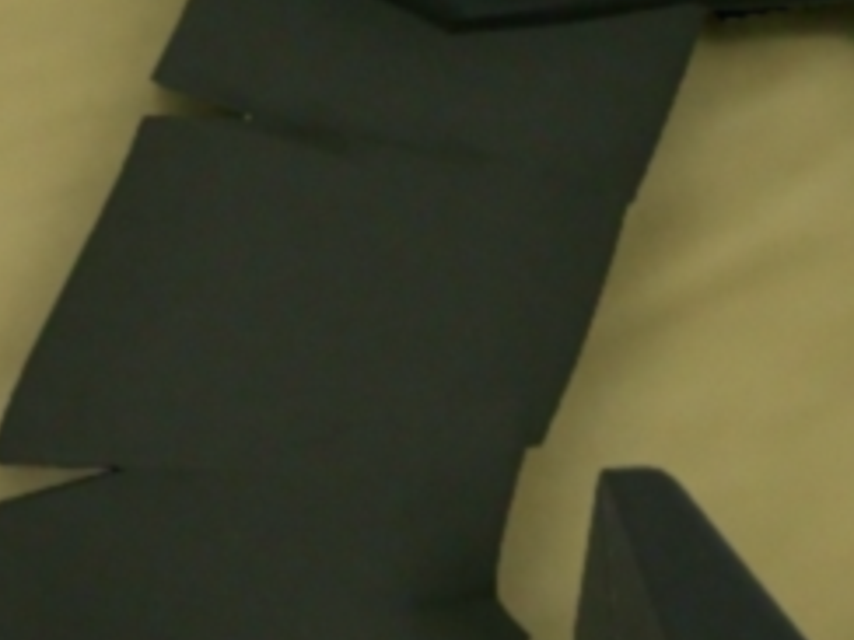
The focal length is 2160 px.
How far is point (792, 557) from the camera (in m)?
0.16
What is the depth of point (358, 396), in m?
0.16
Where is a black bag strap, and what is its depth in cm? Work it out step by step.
Location: (285, 438)
Endpoints: (77, 259), (580, 348)
Span in the image = √((580 - 77)² + (348 - 259)²) = 511 px
True span ≈ 3.8 cm
Depth = focal length · true span / span in the image = 2160 · 3.8 / 511 = 16.1 cm
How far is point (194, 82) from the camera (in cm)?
16.7
